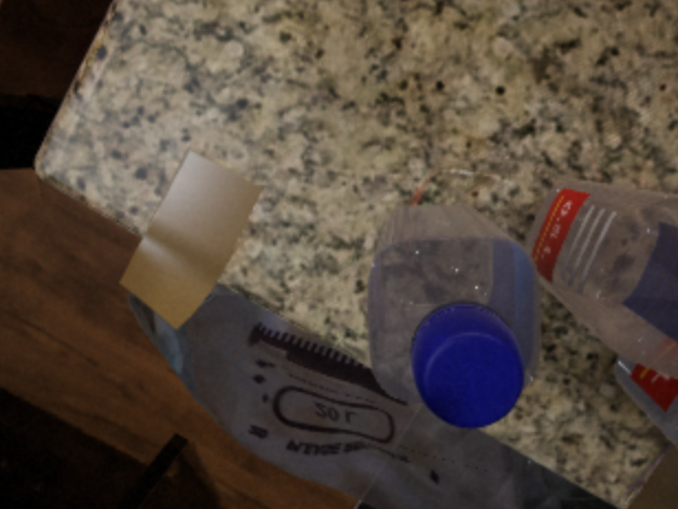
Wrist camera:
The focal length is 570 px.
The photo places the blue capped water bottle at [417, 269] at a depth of 18 cm.
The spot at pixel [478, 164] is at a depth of 31 cm.
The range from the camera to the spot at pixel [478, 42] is 30 cm.
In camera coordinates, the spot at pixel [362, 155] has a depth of 32 cm.
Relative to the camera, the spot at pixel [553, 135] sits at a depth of 30 cm.
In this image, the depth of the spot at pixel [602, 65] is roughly 29 cm.
